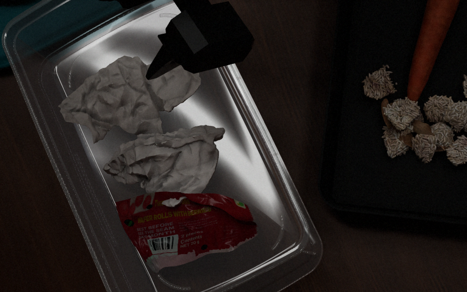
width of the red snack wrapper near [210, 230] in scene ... 6.8 centimeters
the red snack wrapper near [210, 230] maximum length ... 12.2 centimeters
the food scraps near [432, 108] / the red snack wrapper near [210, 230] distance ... 24.1 centimeters
